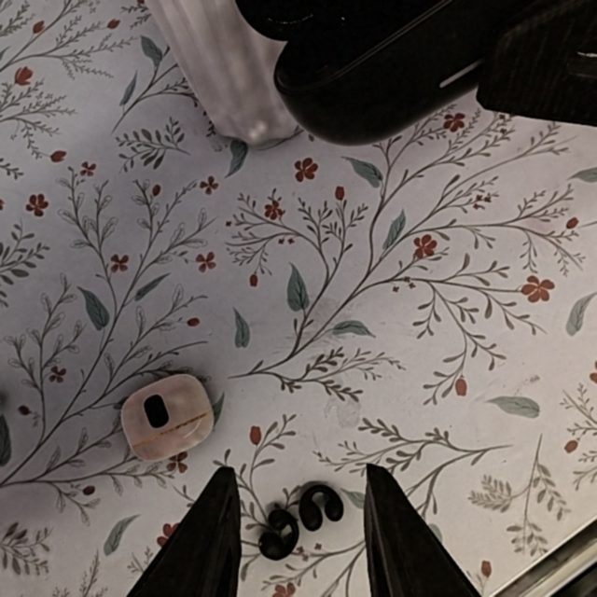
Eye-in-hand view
1. Depth estimate for the pale pink earbud case located at (154, 418), please.
Around 21.9 cm.
2. depth from camera for point (451, 213)
About 24.1 cm.
3. For this image, is point (118, 475) less than 60 cm away from the camera? (yes/no)
yes
4. If I drew a straight line from point (496, 73) to point (201, 351), how long would it be?
Somewhere around 21.9 cm.
5. Depth to the black wireless earbud located at (311, 510), please.
21.4 cm or so.
